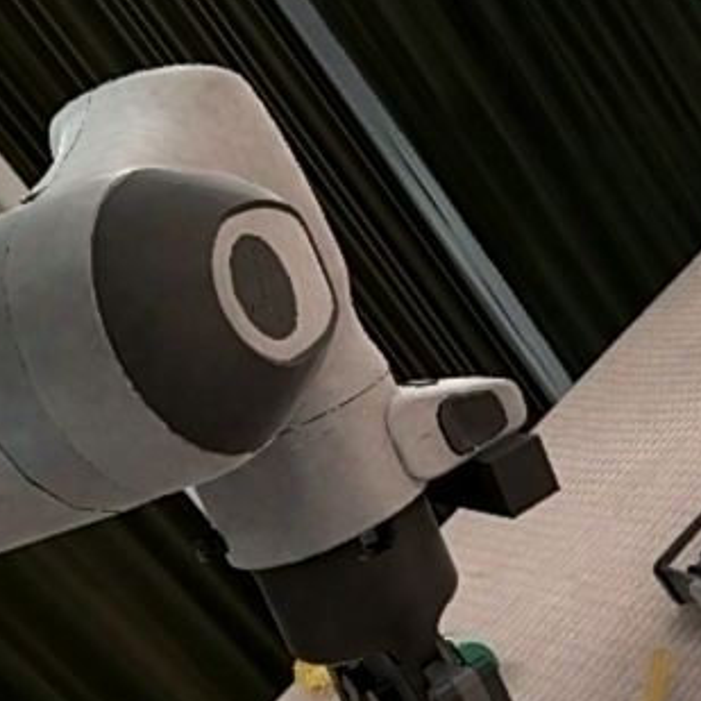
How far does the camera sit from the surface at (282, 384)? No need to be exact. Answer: The surface at (282, 384) sits about 30 cm away.
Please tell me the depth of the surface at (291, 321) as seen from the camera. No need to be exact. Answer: Close to 31 cm.
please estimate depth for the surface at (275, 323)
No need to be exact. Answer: 30 cm from the camera.
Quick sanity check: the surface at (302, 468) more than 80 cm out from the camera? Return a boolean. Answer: False
